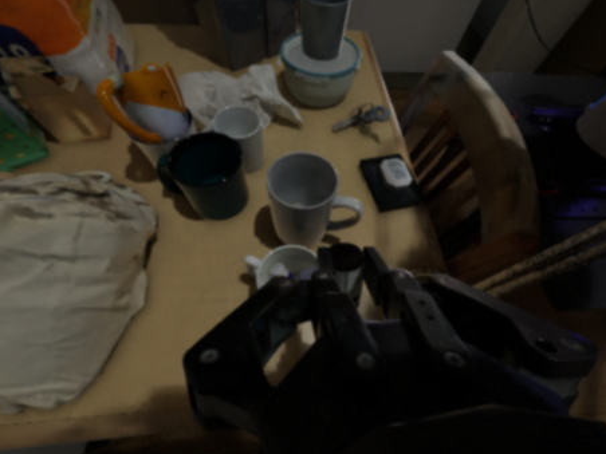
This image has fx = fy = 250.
The separation between the fingertips and the cream cloth bag at <22, 283> measures 33 cm.
In this image, the orange cup at <148, 93> sits on the gripper's left.
Looking through the wrist camera, the vertical separation between the gripper's forward line and the chair at <500, 143> is 7 cm up.
With the gripper as reference, the chair at <500, 143> sits to the right.
